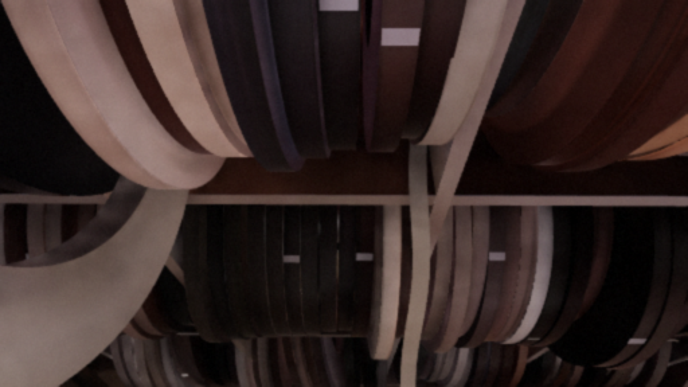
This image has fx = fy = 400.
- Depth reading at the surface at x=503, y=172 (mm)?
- Approximately 428 mm
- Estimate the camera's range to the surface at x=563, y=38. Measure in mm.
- Approximately 267 mm
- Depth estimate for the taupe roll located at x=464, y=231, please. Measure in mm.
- Approximately 541 mm
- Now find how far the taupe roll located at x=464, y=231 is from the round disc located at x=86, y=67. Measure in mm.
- Approximately 463 mm
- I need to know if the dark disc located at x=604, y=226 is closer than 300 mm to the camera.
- No
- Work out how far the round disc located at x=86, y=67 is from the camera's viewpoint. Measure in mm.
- Approximately 201 mm
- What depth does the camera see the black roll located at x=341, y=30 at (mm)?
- Approximately 215 mm
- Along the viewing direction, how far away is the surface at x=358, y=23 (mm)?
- Approximately 213 mm
